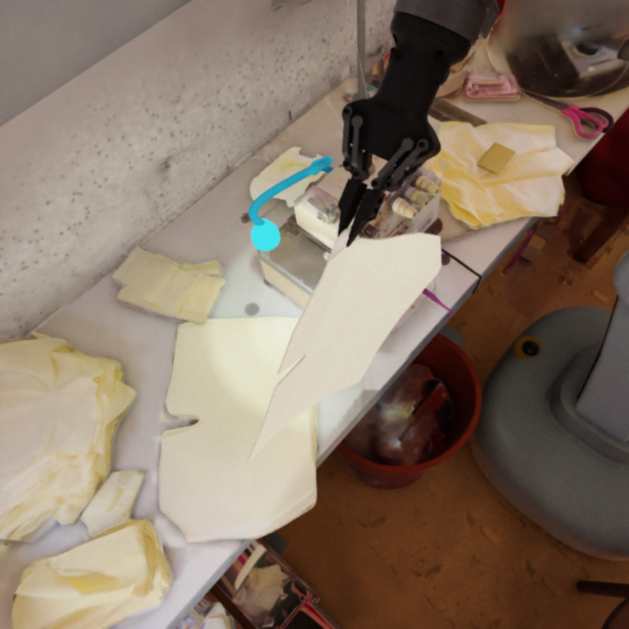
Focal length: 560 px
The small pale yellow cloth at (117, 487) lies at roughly 865 mm from the camera.
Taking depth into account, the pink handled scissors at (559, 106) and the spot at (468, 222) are 384 mm apart.
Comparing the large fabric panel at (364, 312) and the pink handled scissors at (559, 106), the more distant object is the pink handled scissors.
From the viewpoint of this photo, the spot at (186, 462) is 878 mm away.
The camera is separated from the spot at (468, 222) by 1062 mm.
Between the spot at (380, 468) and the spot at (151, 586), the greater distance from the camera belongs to the spot at (380, 468).
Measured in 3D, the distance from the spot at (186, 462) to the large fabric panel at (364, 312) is 394 mm.
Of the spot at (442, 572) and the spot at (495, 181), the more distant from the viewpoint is the spot at (442, 572).
